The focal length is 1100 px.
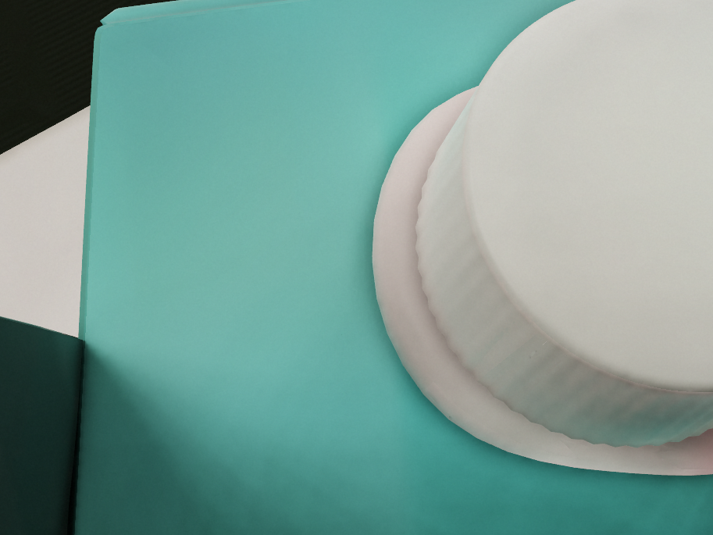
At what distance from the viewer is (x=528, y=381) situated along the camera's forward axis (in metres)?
0.07

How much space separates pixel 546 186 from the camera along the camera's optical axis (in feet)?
0.22

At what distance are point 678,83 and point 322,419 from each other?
0.03 meters

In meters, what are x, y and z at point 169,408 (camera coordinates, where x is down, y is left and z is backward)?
(0.011, 0.014, -0.082)

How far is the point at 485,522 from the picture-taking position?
0.08 meters

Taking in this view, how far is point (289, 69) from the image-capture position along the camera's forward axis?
88mm

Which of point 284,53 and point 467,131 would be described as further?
point 284,53

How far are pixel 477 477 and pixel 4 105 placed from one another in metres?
0.84

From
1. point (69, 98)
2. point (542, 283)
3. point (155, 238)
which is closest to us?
point (542, 283)

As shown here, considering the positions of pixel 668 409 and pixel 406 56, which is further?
pixel 406 56

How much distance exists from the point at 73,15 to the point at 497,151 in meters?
0.89

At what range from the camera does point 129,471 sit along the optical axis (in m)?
0.08

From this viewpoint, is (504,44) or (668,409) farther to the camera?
(504,44)

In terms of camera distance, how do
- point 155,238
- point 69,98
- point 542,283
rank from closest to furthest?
point 542,283 → point 155,238 → point 69,98

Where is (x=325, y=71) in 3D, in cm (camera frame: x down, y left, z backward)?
(-1.6, 0.2, -8.8)

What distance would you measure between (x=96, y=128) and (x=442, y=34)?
0.03 m

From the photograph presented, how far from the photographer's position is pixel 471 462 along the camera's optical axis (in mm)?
77

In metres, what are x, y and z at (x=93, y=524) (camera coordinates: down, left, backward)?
(0.019, 0.019, -0.080)

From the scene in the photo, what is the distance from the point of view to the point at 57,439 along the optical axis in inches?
3.09

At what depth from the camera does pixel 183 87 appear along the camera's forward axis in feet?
0.29

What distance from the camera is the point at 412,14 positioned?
0.290 ft

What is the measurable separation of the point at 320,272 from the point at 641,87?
0.03 metres
